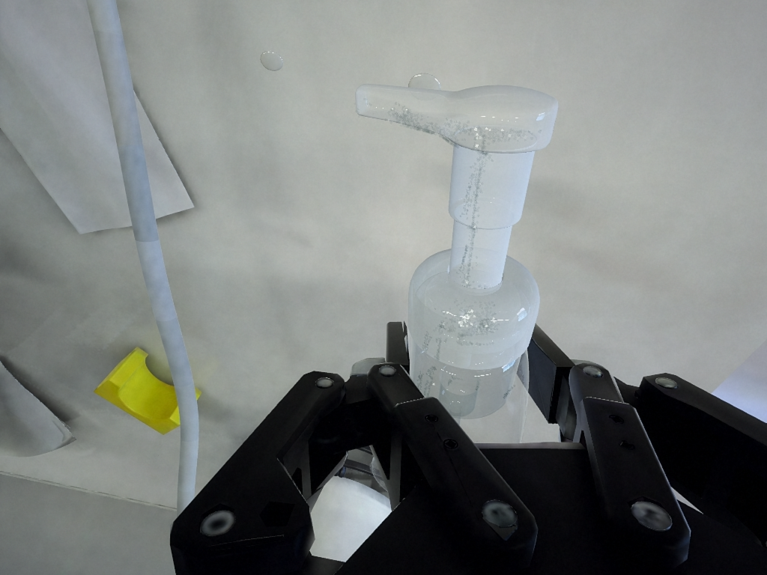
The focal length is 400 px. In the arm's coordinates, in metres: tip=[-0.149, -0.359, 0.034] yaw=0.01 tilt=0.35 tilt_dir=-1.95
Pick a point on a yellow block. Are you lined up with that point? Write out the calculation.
Yellow block: pixel (162, 410)
Where the gripper would land: (457, 331)
Offset right in the picture ≈ -0.209 m
Offset up in the picture ≈ -0.145 m
Picture right, in the arm's axes = (cos(yaw), sin(yaw)) = (cos(0.01), sin(0.01)) = (1.000, 0.010)
Picture up, in the arm's axes = (-sin(yaw), cos(yaw)) = (-0.010, 1.000)
Move = offset right × picture right + offset up × picture up = -0.209 × (1.000, 0.010) + (-0.145) × (-0.010, 1.000) = (-0.208, -0.147) m
Target = tip + move = (-0.149, -0.359) + (-0.208, -0.147) = (-0.357, -0.506) m
Length of the move = √((-0.208)² + (-0.147)²) = 0.255 m
Lined up (within 0.02 m)? 0.255 ≥ 0.02, so no
